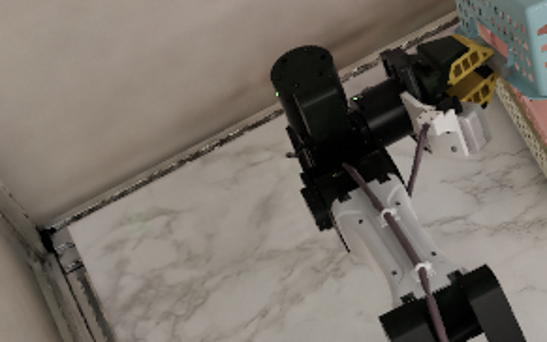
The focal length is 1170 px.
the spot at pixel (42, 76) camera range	1.24m.
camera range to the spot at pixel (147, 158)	1.42m.
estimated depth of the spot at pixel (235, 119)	1.43m.
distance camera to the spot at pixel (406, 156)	1.33m.
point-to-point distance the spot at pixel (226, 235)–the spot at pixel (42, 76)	0.27m.
